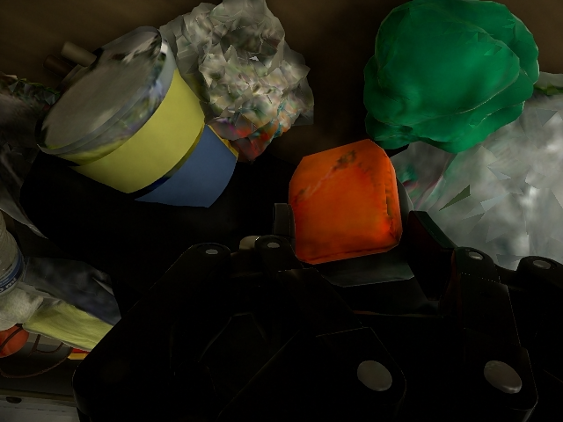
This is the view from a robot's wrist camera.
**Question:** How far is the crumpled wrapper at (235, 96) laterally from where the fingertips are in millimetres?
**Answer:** Measured left/right from the fingertips, the crumpled wrapper at (235, 96) sits 50 mm to the left.

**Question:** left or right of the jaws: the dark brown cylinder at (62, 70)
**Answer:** To bring the tool in line with the dark brown cylinder at (62, 70), nudge it left.

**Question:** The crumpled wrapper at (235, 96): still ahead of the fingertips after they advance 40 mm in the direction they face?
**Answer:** No

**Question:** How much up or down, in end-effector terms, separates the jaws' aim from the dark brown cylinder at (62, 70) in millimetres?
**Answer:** In the eye-in-hand camera, the up/down gap between the gripper's aim and the dark brown cylinder at (62, 70) is 63 mm up.

